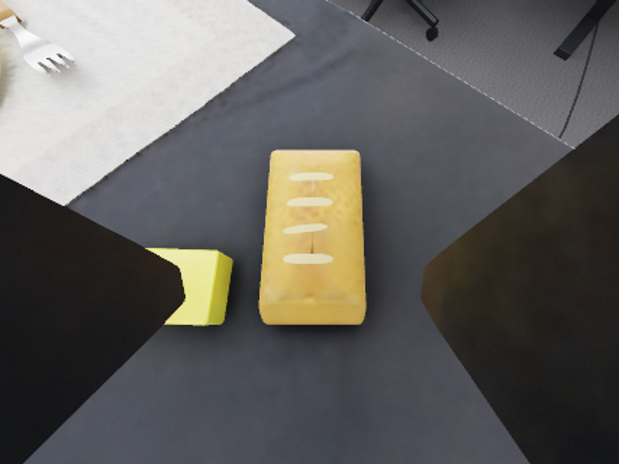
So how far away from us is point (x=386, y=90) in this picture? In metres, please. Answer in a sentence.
The distance between the camera and point (x=386, y=90) comes out to 0.181 m.

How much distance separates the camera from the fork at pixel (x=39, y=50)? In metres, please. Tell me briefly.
The fork at pixel (x=39, y=50) sits 0.204 m from the camera.

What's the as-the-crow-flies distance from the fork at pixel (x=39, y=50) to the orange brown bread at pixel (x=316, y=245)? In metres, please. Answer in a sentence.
The fork at pixel (x=39, y=50) and the orange brown bread at pixel (x=316, y=245) sit about 0.253 m from each other.

